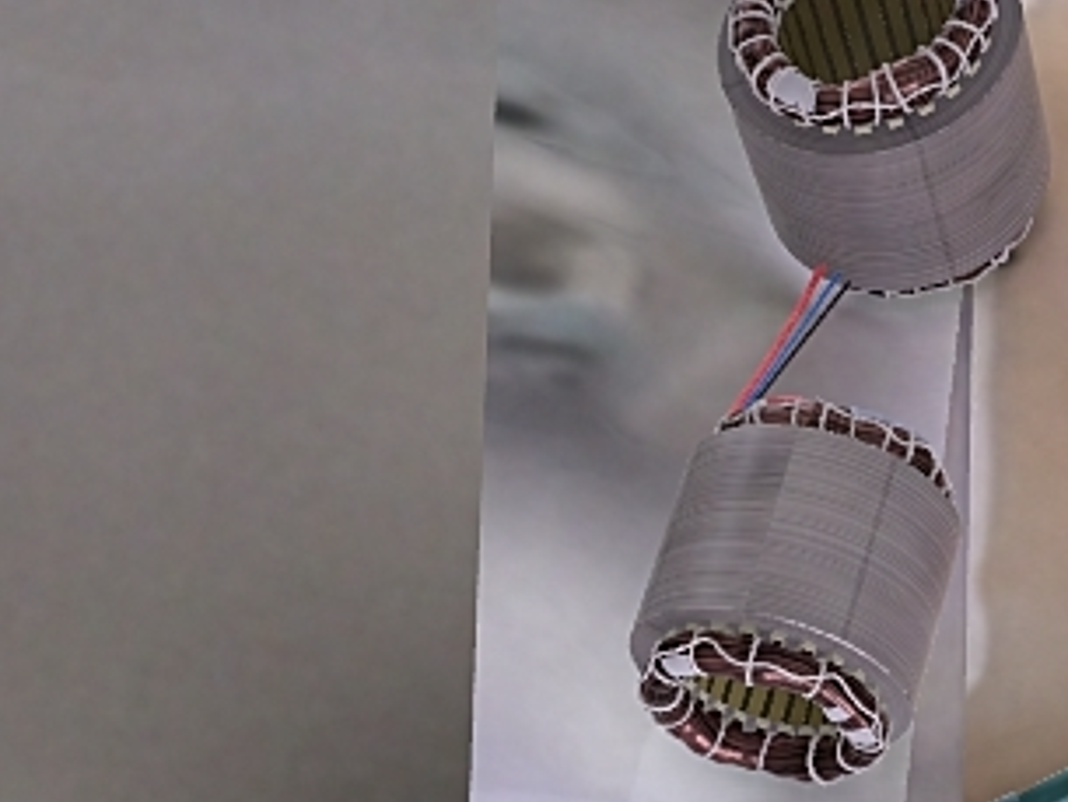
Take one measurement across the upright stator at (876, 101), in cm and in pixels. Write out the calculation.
Real size ≈ 16.0 cm
Edges: (739, 132), (1036, 66)
Size in the image = sqrt((1036 - 739)^2 + (132 - 66)^2) = 304 px
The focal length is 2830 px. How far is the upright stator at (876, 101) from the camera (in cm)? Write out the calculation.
Distance = focal length * real size / size in the image = 2830 * 16.0 / 304 = 148.9 cm
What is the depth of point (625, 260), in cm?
163.3
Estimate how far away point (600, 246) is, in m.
1.64
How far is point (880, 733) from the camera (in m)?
1.37
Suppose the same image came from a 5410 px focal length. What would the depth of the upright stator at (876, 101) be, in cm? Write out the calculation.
Distance = focal length * real size / size in the image = 5410 * 16.0 / 304 = 284.7 cm
